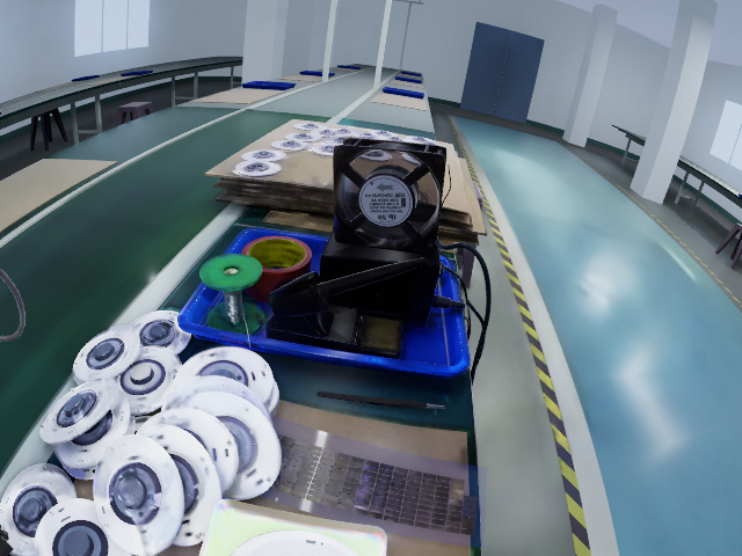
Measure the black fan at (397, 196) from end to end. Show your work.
Real span ≈ 12.1 cm
Endpoints: (334, 190), (443, 201)
Span in the image = √((443 − 334)² + (201 − 190)²) = 110 px
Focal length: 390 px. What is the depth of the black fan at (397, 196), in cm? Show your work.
Distance = focal length × real span ÷ span in the image = 390 × 12.1 ÷ 110 = 42.9 cm
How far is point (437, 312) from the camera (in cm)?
50.3
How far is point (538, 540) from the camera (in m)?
0.843
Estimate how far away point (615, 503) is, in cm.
93.0
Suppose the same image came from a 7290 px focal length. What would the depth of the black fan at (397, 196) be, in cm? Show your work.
Distance = focal length × real span ÷ span in the image = 7290 × 12.1 ÷ 110 = 801.9 cm
